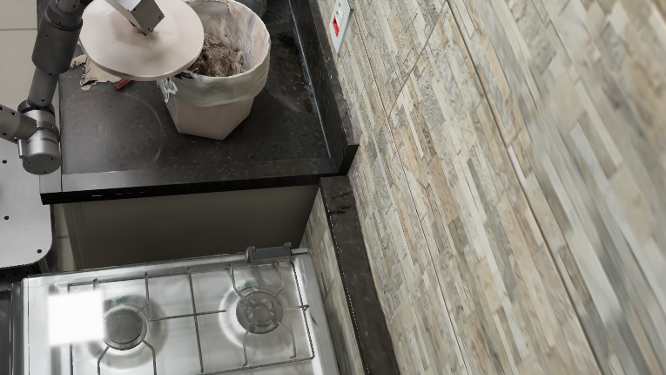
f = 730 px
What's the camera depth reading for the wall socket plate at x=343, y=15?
The distance from the camera to the wall socket plate at x=343, y=15 is 1.5 m.
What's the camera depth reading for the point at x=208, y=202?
The distance from the camera to the point at x=208, y=202 is 1.6 m.
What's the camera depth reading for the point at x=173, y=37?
The distance from the camera to the point at x=173, y=37 is 1.3 m.
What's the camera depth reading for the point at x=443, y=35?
The distance from the camera to the point at x=443, y=35 is 1.1 m.
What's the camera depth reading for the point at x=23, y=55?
The distance from the camera to the point at x=23, y=55 is 2.7 m.
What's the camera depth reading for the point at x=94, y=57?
The distance from the camera to the point at x=94, y=57 is 1.3 m.
